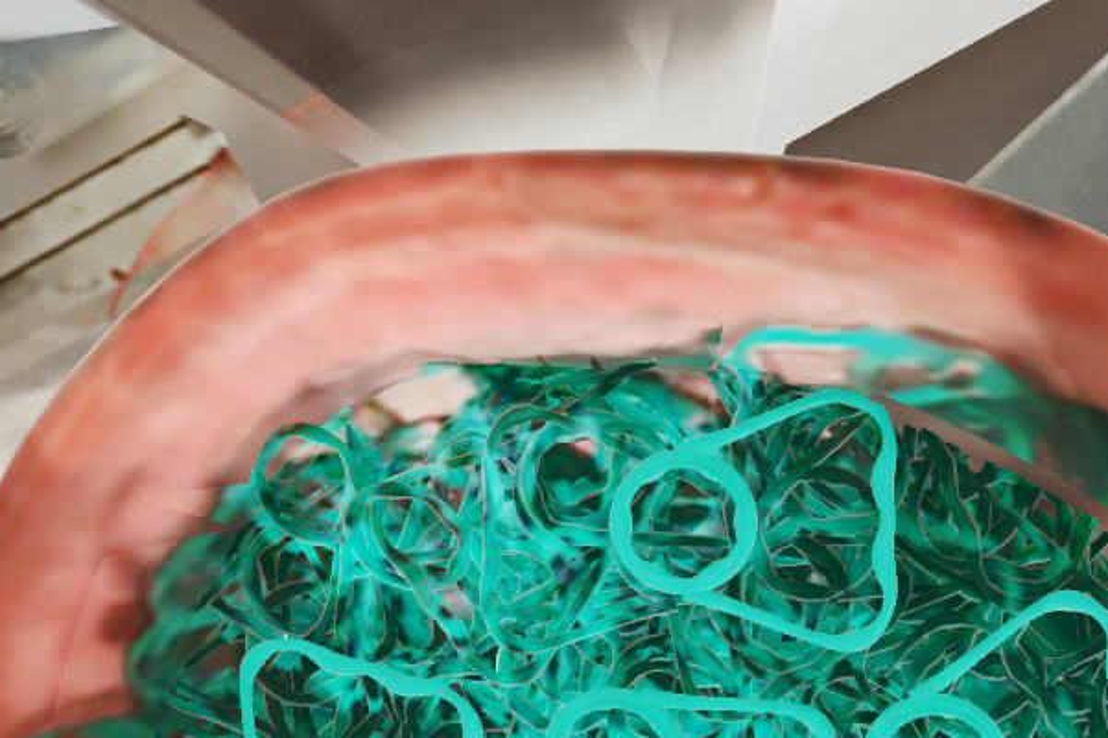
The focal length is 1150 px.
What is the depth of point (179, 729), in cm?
32.4
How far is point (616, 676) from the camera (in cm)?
27.8
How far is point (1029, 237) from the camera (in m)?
0.18
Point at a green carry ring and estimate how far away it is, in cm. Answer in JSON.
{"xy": [742, 493], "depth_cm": 25.5}
